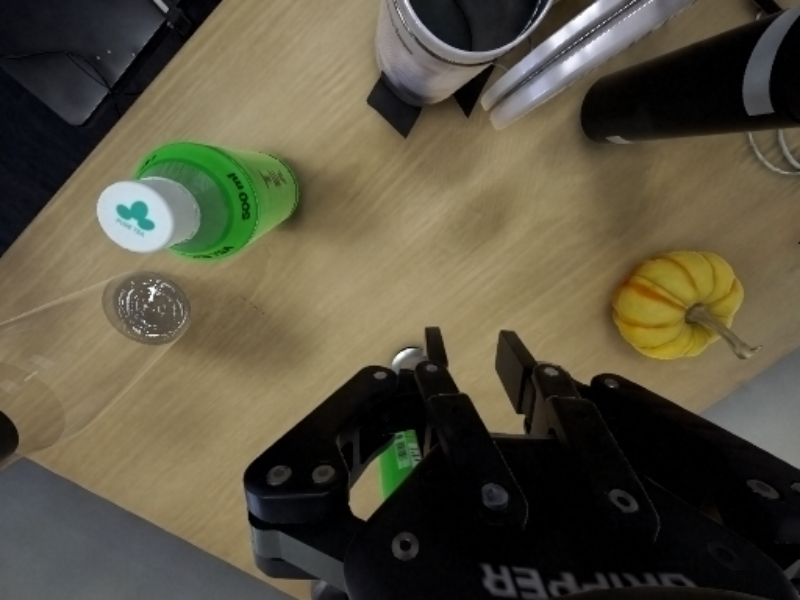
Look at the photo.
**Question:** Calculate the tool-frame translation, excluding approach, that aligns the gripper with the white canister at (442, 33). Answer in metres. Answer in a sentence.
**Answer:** In the end effector's frame, pointing the fingers straight at the white canister at (442, 33) calls for a shift of 0.001 m right and 0.200 m up.

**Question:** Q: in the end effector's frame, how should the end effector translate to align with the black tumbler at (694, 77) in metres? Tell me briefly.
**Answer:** Approximately 0.159 m right and 0.141 m up.

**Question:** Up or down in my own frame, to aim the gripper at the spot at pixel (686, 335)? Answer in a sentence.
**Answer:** In the end effector's frame, the vertical direction toward the spot at pixel (686, 335) is down.

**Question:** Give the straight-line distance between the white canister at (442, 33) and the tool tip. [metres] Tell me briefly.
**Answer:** roughly 0.293 m

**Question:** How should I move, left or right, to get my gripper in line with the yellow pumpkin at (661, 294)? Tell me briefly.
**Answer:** Right, judging by the image.

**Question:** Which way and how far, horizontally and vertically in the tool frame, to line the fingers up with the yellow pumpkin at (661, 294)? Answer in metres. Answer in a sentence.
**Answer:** To line the gripper up with the yellow pumpkin at (661, 294) in its own frame, it should move 0.239 m right and 0.036 m down.

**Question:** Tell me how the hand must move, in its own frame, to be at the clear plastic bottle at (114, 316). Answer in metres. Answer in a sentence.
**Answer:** Using the gripper's own axes, the move from the fingertips to the clear plastic bottle at (114, 316) is 0.256 m left, 0.022 m down and 0.091 m forward.

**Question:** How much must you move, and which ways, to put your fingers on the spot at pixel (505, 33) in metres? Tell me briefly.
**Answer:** Should be 0.038 m right, 0.174 m up and 0.136 m forward.

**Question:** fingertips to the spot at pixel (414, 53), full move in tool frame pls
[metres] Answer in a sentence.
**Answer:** It's 0.026 m left, 0.150 m up and 0.095 m forward.

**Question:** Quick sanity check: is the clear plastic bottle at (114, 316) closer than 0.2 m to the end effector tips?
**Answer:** No

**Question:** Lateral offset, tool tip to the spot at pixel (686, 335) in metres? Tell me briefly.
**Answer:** 0.275 m right, more or less.

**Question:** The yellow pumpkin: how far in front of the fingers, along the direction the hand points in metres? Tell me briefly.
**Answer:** About 0.196 m along the axis.

